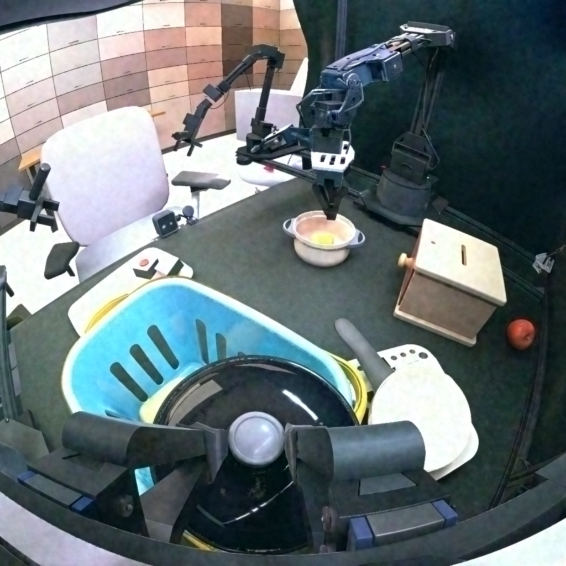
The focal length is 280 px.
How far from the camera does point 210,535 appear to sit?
8.8cm

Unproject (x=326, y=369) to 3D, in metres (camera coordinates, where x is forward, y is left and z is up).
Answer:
(0.214, -0.035, -0.070)

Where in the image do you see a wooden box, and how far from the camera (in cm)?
(455, 298), 33.9 cm

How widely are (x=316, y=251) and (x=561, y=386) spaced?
461 mm

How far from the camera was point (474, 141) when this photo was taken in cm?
53.8

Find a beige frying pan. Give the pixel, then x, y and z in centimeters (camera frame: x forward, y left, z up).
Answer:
(426, 405), at (26.8, -16.5, -14.1)

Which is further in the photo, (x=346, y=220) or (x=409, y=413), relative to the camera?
(x=346, y=220)

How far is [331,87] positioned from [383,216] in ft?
1.104

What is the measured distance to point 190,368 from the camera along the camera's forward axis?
340mm

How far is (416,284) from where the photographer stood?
362 mm

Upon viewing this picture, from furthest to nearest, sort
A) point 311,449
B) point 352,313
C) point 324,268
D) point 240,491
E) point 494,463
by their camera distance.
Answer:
point 324,268, point 352,313, point 494,463, point 240,491, point 311,449

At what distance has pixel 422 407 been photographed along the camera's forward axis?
267 millimetres

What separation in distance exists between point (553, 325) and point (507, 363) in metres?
0.175

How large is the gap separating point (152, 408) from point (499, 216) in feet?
2.767

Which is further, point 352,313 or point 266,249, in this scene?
point 266,249

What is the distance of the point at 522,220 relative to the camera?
1.698 ft

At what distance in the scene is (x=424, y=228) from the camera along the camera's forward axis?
0.405m

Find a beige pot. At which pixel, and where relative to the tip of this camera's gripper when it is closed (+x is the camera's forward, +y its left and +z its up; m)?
(299, 226), offset (0.404, -0.044, 0.178)

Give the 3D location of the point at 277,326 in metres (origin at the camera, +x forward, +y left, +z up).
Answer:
(0.241, 0.005, -0.038)

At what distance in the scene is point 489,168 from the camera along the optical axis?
52.9cm
